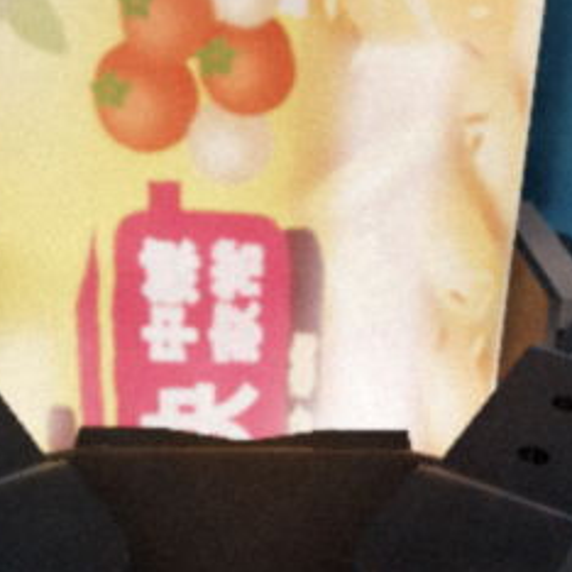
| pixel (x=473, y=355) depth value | 14.2 cm |
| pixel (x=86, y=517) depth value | 6.7 cm |
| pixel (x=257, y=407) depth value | 14.4 cm |
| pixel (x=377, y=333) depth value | 14.0 cm |
